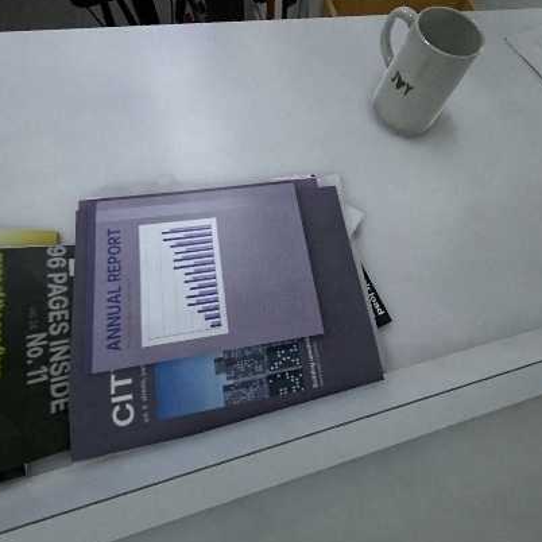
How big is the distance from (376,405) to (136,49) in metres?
0.558

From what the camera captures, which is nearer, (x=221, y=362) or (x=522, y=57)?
(x=221, y=362)

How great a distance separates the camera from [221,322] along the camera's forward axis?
0.834 ft

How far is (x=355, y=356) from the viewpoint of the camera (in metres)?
0.254

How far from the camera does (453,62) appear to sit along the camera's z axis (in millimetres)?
282

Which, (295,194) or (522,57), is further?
(522,57)

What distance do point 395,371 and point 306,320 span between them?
4.73 inches

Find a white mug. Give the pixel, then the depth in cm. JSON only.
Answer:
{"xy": [410, 80], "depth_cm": 31.4}

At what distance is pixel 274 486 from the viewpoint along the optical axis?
0.156m

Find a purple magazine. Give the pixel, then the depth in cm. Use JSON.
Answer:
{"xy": [196, 298], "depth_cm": 26.0}

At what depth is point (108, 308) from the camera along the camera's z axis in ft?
0.830

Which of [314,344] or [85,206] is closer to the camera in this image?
[314,344]

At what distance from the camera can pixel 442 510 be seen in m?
0.104

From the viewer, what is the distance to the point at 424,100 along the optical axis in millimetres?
324

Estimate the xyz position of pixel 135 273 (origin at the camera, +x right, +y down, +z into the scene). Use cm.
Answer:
(-13.7, 0.3, 26.4)

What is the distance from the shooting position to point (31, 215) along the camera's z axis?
12.08 inches

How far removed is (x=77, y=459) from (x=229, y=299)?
18.6cm

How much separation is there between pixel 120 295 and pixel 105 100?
0.956 ft

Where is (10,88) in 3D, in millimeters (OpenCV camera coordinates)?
(-350, -245, 356)
